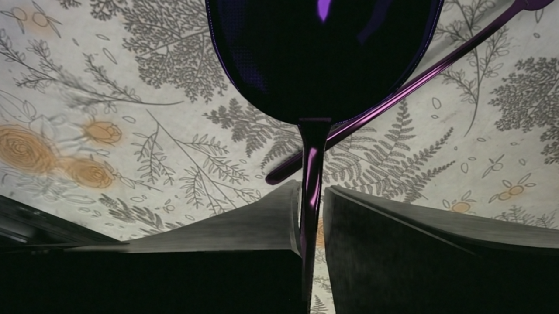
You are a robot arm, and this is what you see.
Estimate depth: the dark purple fork @ 432,72. Report lengths in m. Just the number.
0.170

The spot at 30,248 is how far from the camera? Report lengths in m. Just the number.
0.287

Estimate the distance between the camera and the spot at 77,25. Report lengths in m. Just the number.
0.167

